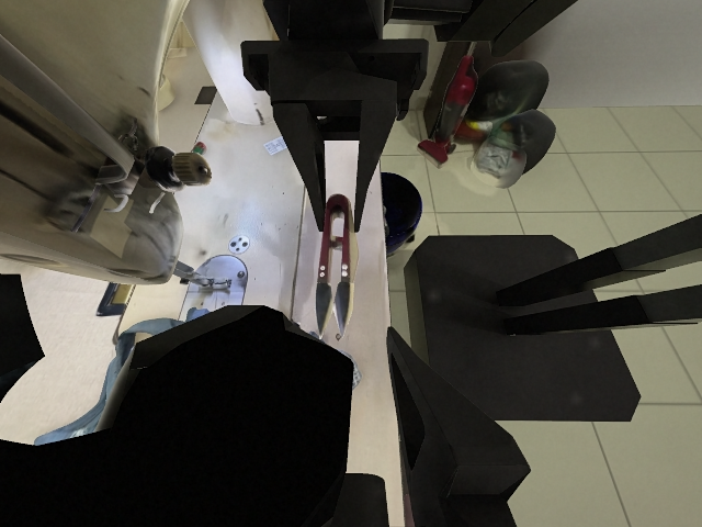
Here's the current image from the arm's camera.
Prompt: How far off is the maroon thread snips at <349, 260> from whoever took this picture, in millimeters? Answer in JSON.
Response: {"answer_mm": 150}

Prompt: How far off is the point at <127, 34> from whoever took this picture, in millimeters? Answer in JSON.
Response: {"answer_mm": 108}

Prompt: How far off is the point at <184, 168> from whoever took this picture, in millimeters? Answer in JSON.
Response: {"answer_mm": 117}

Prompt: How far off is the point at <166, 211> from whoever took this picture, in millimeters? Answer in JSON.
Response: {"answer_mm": 146}

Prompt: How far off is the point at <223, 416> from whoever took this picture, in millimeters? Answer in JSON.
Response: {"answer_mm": 20}

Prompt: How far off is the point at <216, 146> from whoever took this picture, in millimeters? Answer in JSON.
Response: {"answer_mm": 312}

